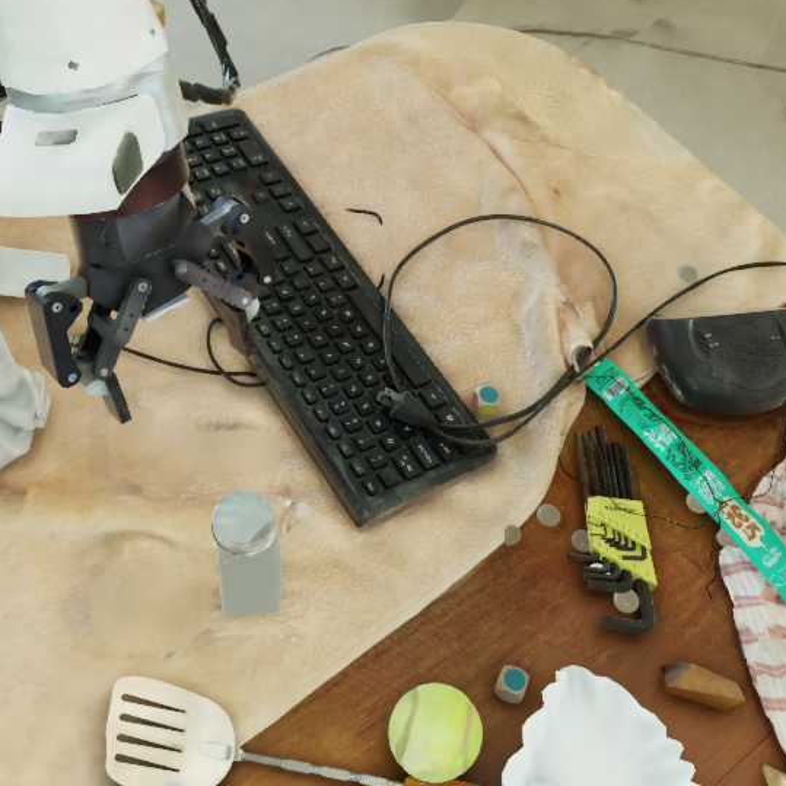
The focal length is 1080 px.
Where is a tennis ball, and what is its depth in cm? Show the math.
Location: (441, 712)
Edges: (401, 698), (469, 767)
Size in pixels = sqrt((469 - 401)^2 + (767 - 698)^2) = 97 px
Actual size ≈ 6.2 cm
Depth = focal length * actual size / size in pixels = 1080 * 6.2 / 97 = 69.0 cm
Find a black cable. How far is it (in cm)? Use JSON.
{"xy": [406, 407], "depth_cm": 86.3}
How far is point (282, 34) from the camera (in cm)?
237.4
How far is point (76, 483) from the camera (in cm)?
83.9
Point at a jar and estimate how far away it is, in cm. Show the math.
Location: (248, 576)
Edges: (219, 580), (281, 573)
Size in pixels = sqrt((281 - 219)^2 + (580 - 573)^2) = 62 px
Actual size ≈ 4.3 cm
Depth = focal length * actual size / size in pixels = 1080 * 4.3 / 62 = 74.9 cm
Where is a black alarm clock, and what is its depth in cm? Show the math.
Location: (729, 369)
Edges: (725, 310), (733, 413)
Size in pixels = sqrt((733 - 725)^2 + (413 - 310)^2) = 103 px
Actual size ≈ 9.3 cm
Depth = focal length * actual size / size in pixels = 1080 * 9.3 / 103 = 97.5 cm
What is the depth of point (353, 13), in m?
2.443
